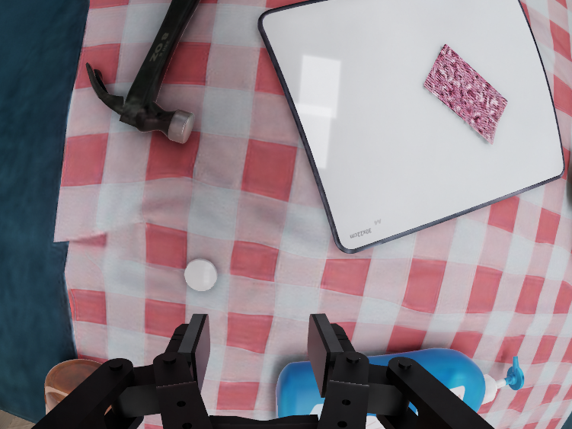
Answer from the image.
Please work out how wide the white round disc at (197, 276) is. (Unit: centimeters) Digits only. 2.9
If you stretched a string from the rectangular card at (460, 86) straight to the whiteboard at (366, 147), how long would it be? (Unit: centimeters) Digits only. 11.9
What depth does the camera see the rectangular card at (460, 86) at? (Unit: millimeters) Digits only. 241
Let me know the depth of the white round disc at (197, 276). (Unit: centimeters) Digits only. 29.1
